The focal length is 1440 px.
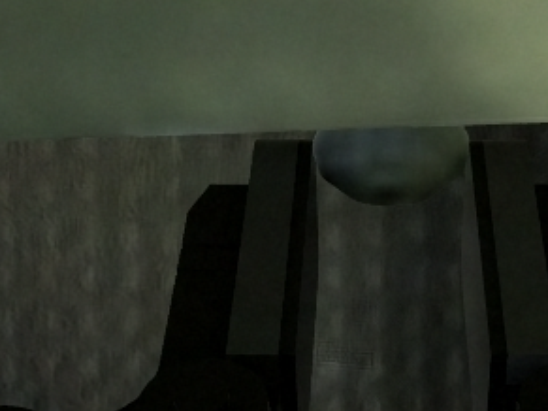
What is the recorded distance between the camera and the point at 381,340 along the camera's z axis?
2.234 feet

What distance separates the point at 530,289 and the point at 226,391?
0.109 feet

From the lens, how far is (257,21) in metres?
0.122

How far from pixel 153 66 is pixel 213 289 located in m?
0.035

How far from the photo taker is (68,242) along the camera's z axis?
67.1 cm

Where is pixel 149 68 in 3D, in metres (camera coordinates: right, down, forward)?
(-0.010, -0.012, 0.123)

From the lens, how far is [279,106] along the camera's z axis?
0.123m

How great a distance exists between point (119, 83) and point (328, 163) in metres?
0.042

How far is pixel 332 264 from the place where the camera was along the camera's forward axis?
26.47 inches

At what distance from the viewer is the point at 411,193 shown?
0.520ft

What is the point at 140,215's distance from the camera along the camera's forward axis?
2.190 feet

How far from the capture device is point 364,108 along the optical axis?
0.123 m

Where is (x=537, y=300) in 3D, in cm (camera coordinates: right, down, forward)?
(2.6, 0.9, 14.1)

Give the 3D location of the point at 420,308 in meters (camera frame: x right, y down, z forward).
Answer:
(0.069, 0.048, 0.677)

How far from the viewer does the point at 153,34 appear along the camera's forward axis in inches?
4.80
